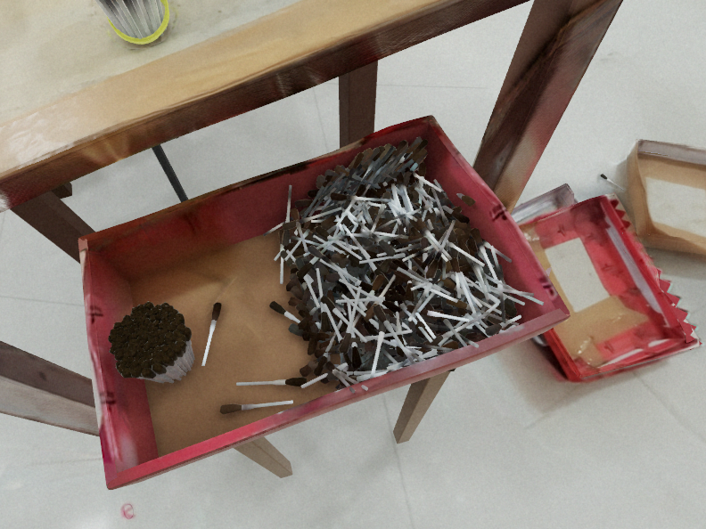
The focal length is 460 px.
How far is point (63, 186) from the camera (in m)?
1.163
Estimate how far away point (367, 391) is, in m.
0.325
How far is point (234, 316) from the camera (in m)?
0.413
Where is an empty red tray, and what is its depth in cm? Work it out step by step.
Location: (605, 314)
Edges: (572, 205), (636, 363)
Apparent size = √((636 - 572)² + (363 - 205)²) = 170 px
Actual size ≈ 34.3 cm
Depth = focal length × actual size / apparent size = 460 × 34.3 / 170 = 92.8 cm
